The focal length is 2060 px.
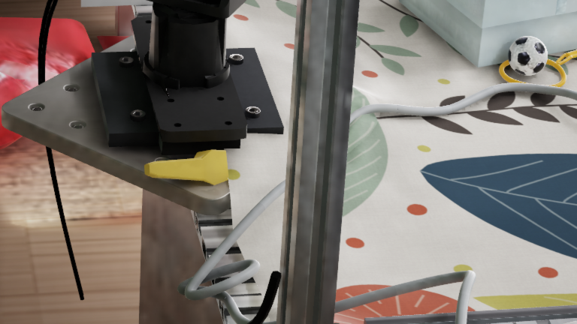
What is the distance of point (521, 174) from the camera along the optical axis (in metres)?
1.664

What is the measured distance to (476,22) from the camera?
180.2 cm

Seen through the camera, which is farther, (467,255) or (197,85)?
(197,85)

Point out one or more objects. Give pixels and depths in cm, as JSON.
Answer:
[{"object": "orange ring", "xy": [568, 55], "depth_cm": 184.0}, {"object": "grey power cable", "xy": [191, 287], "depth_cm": 146.8}]

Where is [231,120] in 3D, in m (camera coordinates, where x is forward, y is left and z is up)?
(1.619, 0.045, 0.033)

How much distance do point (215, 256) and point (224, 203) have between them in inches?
4.02

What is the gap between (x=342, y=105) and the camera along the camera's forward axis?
1291 millimetres

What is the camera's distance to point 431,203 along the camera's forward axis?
5.295ft

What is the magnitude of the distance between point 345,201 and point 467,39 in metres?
0.290

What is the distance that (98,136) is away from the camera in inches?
64.86

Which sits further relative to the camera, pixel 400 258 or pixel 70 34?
pixel 70 34

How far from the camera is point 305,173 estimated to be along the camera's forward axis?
1308 millimetres

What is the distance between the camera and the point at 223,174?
1.598 metres

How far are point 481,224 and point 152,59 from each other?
0.299 m

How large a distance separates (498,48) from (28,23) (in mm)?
1690

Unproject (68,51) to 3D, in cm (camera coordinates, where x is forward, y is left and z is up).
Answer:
(332.7, 35.4, 17.9)

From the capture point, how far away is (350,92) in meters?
1.288

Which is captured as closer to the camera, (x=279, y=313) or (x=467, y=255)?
(x=279, y=313)
